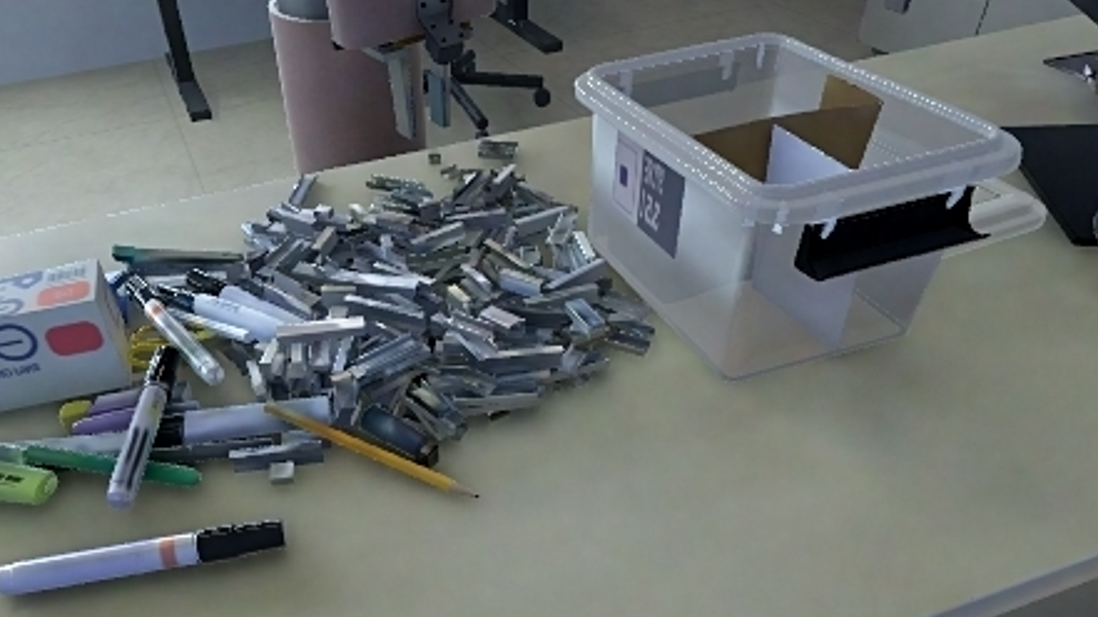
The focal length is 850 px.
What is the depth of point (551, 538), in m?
0.45
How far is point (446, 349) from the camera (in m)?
0.53
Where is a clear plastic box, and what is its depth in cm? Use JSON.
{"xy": [802, 257], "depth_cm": 46.1}
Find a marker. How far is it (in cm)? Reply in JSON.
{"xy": [202, 426], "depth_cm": 51.2}
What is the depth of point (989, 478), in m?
0.46
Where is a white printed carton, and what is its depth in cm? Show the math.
Pixel: (36, 332)
Edges: (11, 276), (37, 402)
Size in pixels = √((37 − 11)² + (402 − 276)²) = 129 px
Real size ≈ 8.2 cm
Distance from the camera = focal length × real size / size in pixels = 850 × 8.2 / 129 = 54.0 cm
